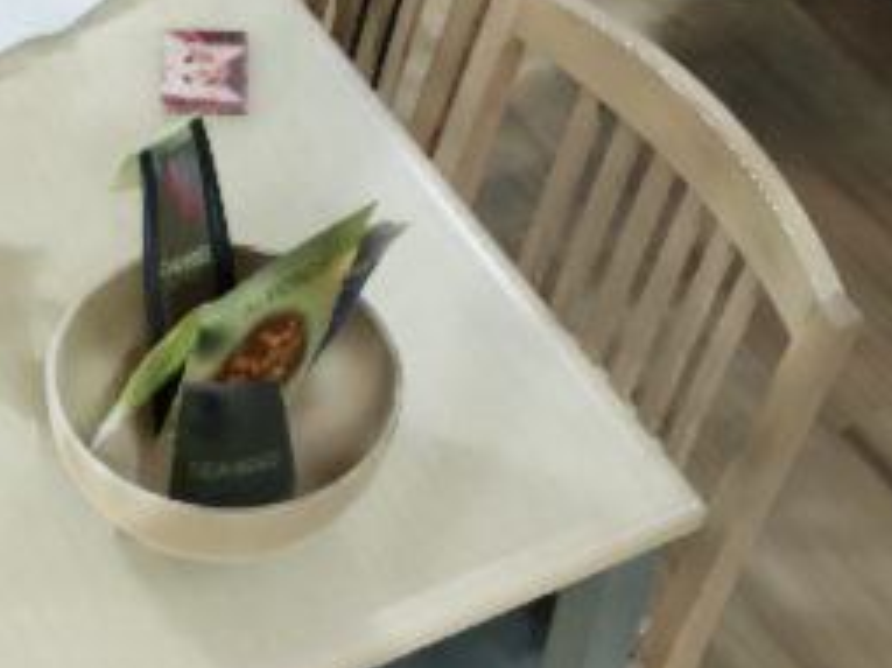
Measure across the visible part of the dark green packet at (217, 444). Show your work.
Physical size ≈ 8.3 cm
Opposite edges: (175, 444), (289, 444)
Size in pixels = 289 - 175 = 114 px
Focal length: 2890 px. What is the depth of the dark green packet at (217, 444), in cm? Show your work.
Depth = focal length * physical size / size in pixels = 2890 * 8.3 / 114 = 210.4 cm
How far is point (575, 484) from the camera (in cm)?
224.2
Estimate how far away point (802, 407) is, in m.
2.28
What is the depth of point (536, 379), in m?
2.31
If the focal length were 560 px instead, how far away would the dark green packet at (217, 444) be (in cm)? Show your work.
Depth = focal length * physical size / size in pixels = 560 * 8.3 / 114 = 40.8 cm
